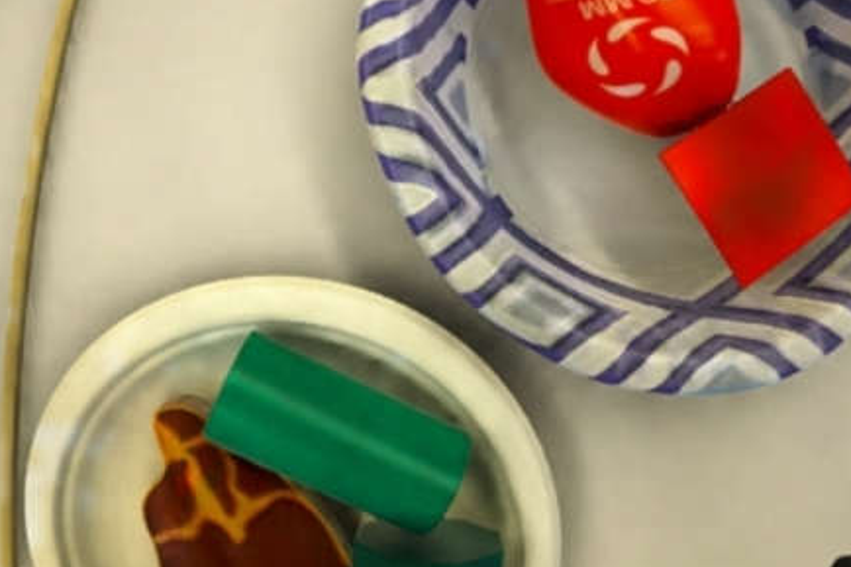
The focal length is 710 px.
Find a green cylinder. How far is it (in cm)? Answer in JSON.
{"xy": [430, 462], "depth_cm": 16.3}
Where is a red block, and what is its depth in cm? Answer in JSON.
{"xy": [789, 181], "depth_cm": 14.1}
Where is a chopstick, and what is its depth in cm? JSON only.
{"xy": [22, 279], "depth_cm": 18.1}
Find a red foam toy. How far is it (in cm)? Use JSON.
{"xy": [642, 42], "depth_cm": 13.0}
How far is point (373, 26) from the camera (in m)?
0.138
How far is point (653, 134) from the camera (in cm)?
15.4
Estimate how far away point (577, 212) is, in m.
0.181
